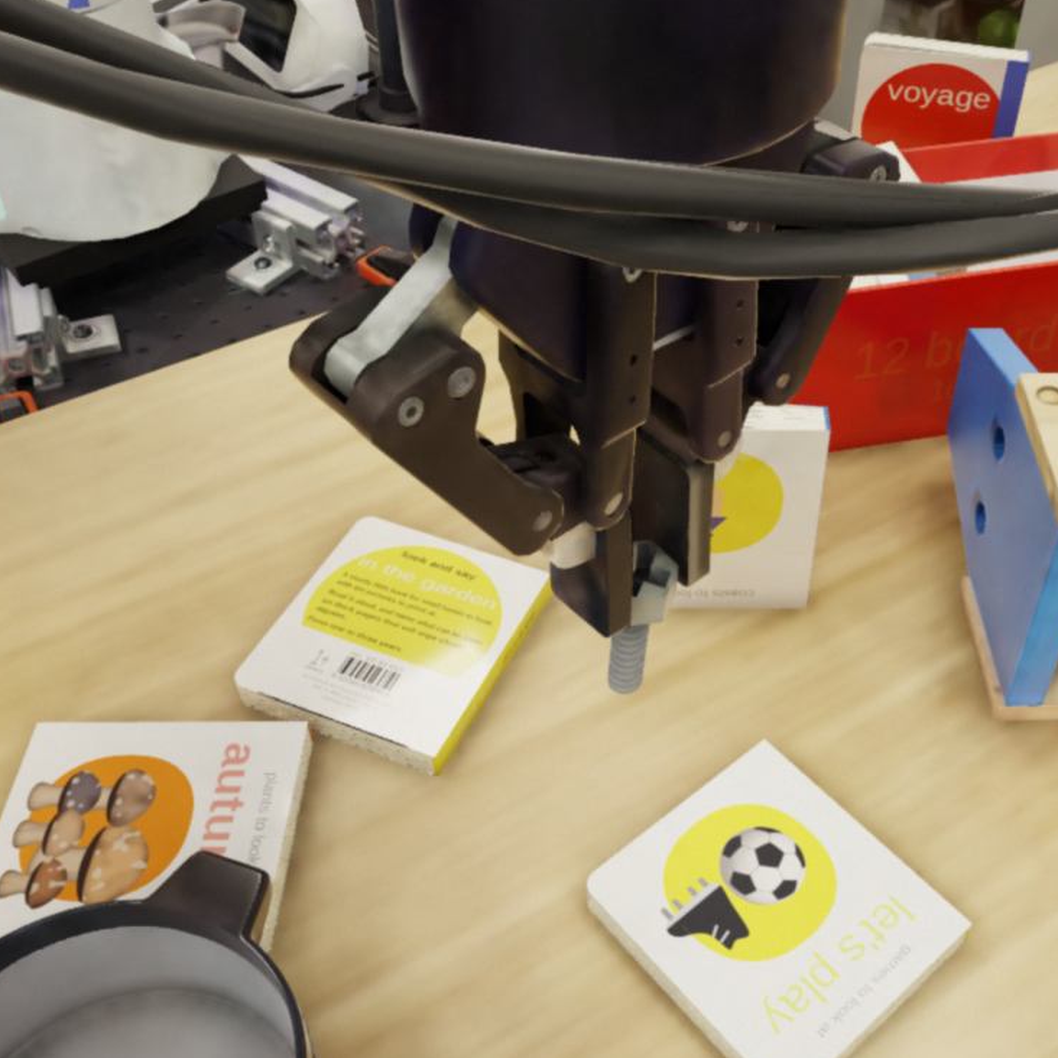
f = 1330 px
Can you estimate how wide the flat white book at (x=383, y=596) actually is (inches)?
3.6

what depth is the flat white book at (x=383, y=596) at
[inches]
21.5

